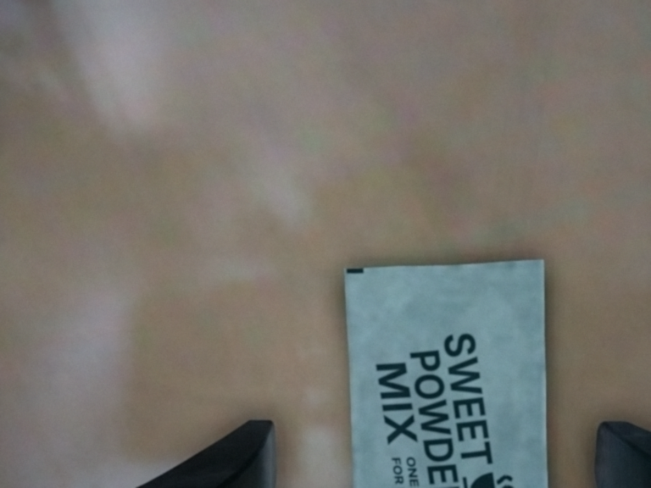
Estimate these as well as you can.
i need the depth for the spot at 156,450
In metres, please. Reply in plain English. The depth of the spot at 156,450 is 0.120 meters.
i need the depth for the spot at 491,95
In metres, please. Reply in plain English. The depth of the spot at 491,95 is 0.113 meters.
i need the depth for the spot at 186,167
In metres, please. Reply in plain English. The depth of the spot at 186,167 is 0.117 meters.
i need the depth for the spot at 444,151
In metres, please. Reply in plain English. The depth of the spot at 444,151 is 0.114 meters.
